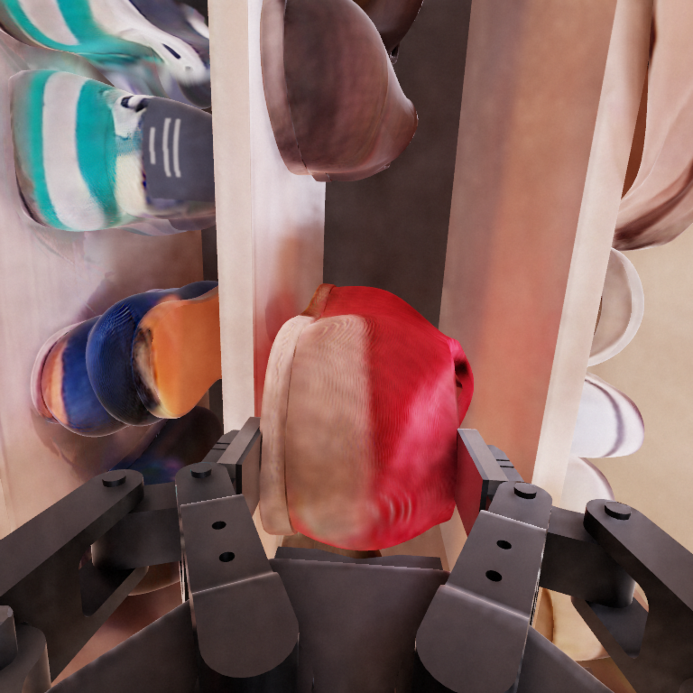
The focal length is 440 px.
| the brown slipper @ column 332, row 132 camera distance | 9.4 inches |
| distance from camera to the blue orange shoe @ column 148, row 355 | 10.5 inches |
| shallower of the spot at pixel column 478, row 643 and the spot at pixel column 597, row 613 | the spot at pixel column 478, row 643 |
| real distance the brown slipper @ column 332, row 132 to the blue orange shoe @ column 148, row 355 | 6.6 inches |
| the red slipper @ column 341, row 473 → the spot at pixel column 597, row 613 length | 2.7 inches |
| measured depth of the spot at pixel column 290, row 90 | 8.5 inches |
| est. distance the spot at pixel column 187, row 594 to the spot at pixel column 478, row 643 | 2.2 inches |
